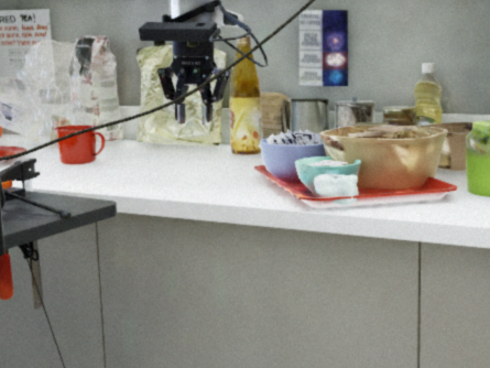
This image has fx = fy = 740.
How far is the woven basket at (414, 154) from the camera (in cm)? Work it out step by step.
True span ≈ 19.0 cm
Edges: (331, 158), (439, 158)
Span in pixels = 439 - 331 = 108 px
Distance = focal length × true span / span in pixels = 740 × 19.0 / 108 = 130.2 cm
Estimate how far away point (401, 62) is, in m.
1.715
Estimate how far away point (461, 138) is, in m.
1.397
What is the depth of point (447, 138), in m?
1.409
